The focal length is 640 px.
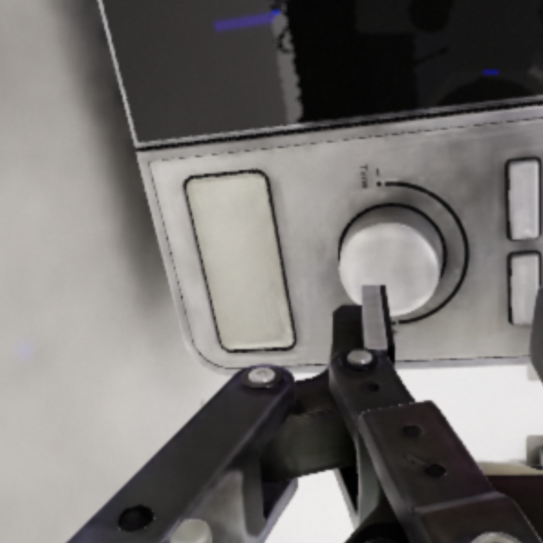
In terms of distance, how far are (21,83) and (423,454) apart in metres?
0.14

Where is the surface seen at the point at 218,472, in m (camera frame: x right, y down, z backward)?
(-0.008, 0.030, -0.093)

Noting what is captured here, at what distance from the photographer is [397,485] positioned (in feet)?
0.26

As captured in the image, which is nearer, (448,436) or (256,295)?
(448,436)

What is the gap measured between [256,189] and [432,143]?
2.08 inches

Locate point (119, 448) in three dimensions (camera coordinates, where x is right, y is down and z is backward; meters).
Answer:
(-0.048, 0.056, -0.204)

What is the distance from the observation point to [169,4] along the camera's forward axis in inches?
7.06

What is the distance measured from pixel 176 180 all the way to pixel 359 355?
0.330 feet

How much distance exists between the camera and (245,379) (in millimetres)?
115

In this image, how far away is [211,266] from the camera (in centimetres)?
20.6

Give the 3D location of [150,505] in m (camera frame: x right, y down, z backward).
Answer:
(-0.016, 0.032, -0.087)

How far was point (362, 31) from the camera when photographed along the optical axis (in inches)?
6.67

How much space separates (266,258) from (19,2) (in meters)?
0.10

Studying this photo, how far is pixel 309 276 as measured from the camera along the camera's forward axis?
199mm

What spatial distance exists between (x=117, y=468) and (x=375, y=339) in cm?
11.1

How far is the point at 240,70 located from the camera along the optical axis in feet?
0.59

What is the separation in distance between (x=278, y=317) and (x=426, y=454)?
12.4 centimetres

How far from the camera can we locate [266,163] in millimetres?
189

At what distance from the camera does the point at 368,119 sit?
177mm
